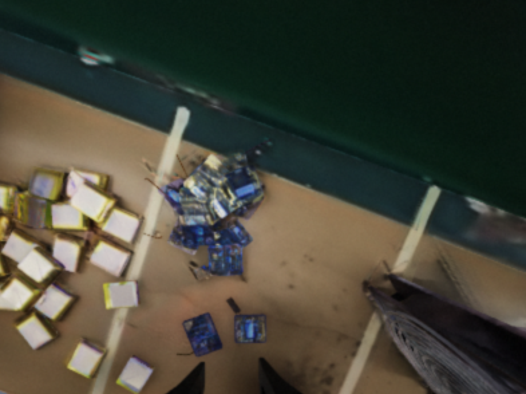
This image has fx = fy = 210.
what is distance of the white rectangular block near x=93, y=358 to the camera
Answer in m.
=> 0.207 m from the camera.
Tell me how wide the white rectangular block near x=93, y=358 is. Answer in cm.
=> That'd be about 2.8 cm.
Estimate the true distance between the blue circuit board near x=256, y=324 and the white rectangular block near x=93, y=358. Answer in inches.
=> My estimate is 6.6 in.
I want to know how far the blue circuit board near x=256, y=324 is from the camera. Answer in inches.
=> Looks like 8.1 in.
